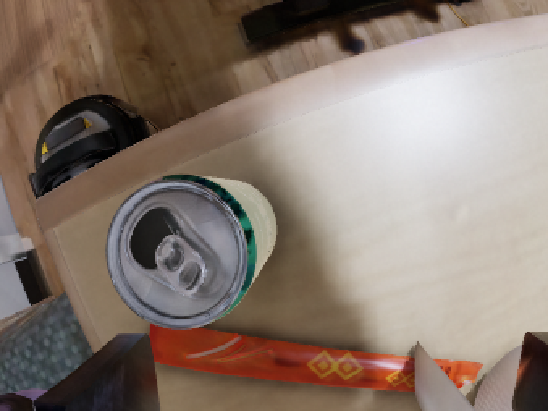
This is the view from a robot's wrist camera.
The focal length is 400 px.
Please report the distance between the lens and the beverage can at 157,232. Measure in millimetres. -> roughly 197 mm
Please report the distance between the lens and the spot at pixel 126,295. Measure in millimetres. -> roughly 142 mm
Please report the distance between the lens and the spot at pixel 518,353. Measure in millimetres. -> roughly 218 mm
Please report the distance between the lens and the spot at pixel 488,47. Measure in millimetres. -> roughly 223 mm
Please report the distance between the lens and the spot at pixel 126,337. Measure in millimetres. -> roughly 81 mm
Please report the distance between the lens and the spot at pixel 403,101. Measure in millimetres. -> roughly 230 mm
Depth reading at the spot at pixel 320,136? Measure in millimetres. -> roughly 235 mm
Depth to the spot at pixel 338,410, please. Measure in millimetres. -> roughly 240 mm
